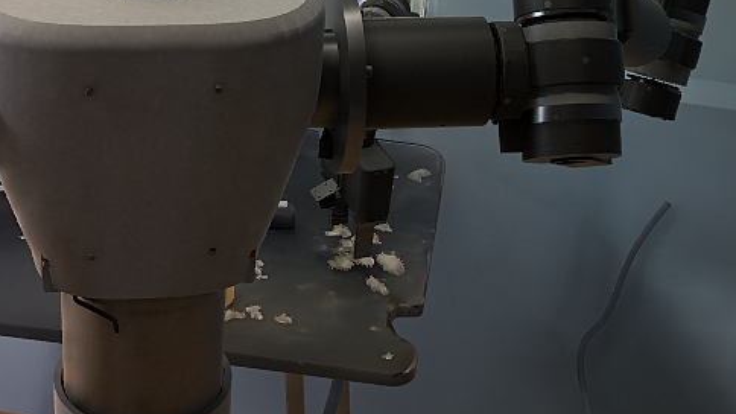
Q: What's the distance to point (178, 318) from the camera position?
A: Estimated at 4.6 feet.
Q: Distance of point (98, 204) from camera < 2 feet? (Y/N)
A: N.
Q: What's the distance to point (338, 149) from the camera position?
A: It's roughly 4.5 feet from the lens.
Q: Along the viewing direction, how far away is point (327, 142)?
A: Approximately 4.6 feet.
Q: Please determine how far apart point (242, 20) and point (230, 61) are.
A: Straight line: 0.1 feet.
